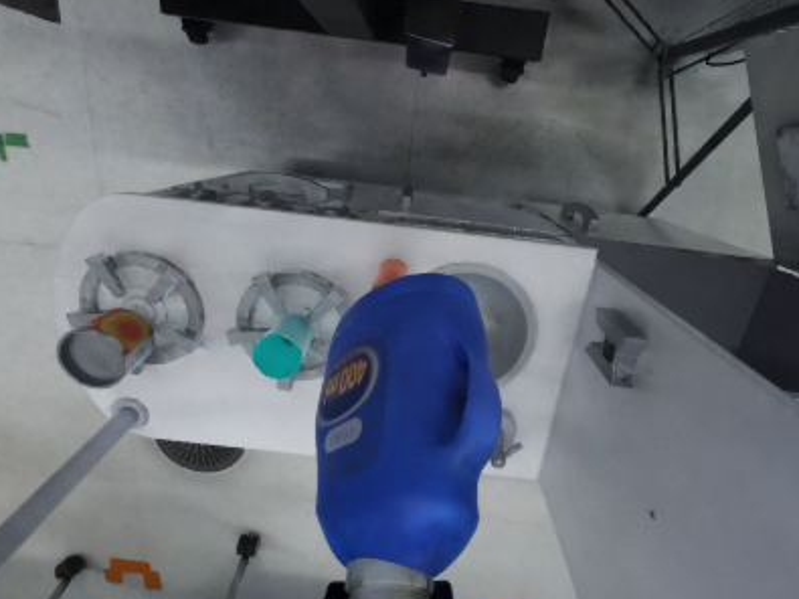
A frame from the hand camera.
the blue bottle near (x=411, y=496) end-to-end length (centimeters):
9.9
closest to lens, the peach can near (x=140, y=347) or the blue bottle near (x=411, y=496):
blue bottle
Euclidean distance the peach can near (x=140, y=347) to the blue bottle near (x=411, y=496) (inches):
17.3
